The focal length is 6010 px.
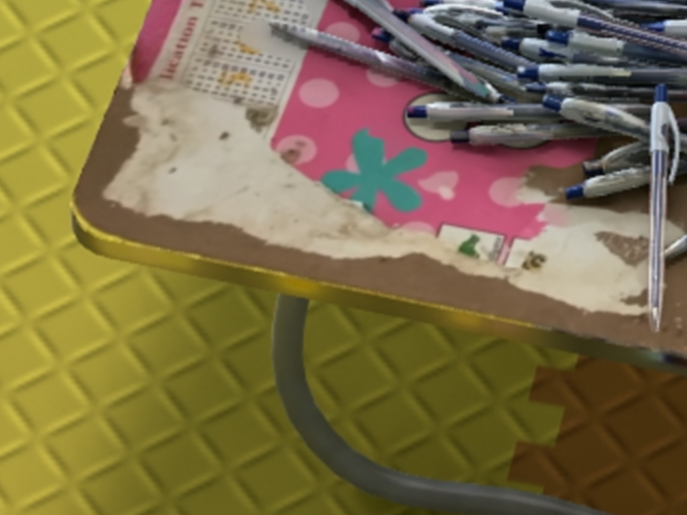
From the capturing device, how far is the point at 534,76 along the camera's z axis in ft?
10.62

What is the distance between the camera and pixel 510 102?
323.4 cm

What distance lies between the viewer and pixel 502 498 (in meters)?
3.39

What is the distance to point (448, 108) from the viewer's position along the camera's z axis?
322.5 cm

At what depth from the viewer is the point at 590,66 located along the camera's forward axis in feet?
10.60

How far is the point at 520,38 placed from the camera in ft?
10.68

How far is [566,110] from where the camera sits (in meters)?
3.21

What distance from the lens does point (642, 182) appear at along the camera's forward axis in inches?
125.67

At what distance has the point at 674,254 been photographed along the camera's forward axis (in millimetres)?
3165
